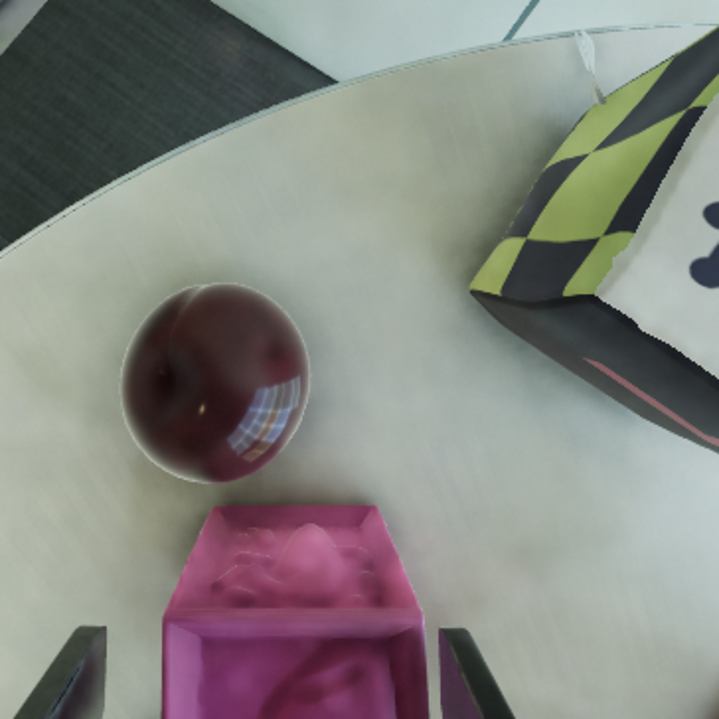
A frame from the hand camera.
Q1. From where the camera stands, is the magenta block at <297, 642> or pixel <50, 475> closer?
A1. The magenta block at <297, 642>

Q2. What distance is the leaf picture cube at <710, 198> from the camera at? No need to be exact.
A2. 8 cm

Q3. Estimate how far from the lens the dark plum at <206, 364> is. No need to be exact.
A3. 10 cm

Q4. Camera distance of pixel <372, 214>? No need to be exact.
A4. 15 cm

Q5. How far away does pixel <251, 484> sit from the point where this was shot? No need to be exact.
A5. 16 cm

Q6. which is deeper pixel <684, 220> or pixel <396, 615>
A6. Pixel <396, 615>

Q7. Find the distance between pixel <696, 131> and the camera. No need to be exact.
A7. 8 cm

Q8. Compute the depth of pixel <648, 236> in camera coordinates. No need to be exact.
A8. 9 cm

